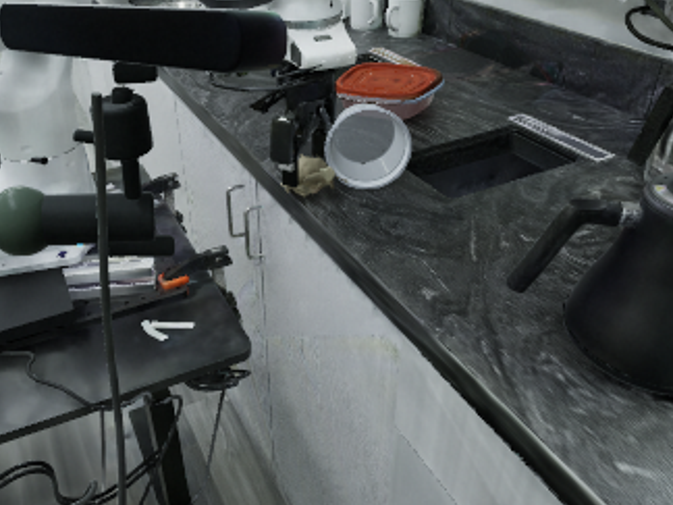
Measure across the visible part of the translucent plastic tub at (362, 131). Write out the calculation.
Actual span ≈ 11.7 cm
Edges: (330, 129), (404, 166)
Span in pixels = √((404 − 330)² + (166 − 129)²) = 83 px
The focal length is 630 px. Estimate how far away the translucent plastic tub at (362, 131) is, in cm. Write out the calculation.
Depth = focal length × actual span ÷ span in pixels = 630 × 11.7 ÷ 83 = 88.8 cm
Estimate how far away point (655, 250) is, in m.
0.517
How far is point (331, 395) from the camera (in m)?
0.979
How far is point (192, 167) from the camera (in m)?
1.423
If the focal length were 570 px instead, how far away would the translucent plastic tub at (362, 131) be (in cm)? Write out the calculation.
Depth = focal length × actual span ÷ span in pixels = 570 × 11.7 ÷ 83 = 80.3 cm
